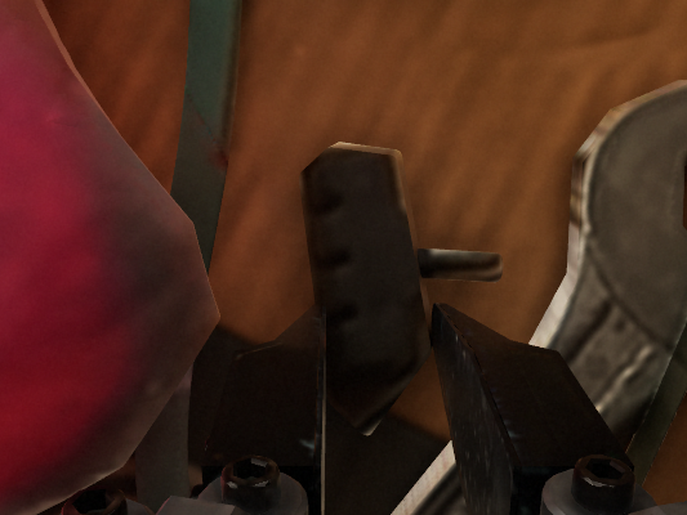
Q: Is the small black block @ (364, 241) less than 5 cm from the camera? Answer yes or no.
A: no
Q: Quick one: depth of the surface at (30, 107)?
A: 8.9 cm or so.
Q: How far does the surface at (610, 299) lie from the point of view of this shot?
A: I'd estimate 14.9 cm.
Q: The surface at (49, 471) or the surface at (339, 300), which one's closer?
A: Pretty sure it's the surface at (49, 471).
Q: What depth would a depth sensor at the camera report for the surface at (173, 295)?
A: The camera is 10.9 cm from the surface at (173, 295).
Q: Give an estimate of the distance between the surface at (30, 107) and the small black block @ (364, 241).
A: That's roughly 5.8 cm.
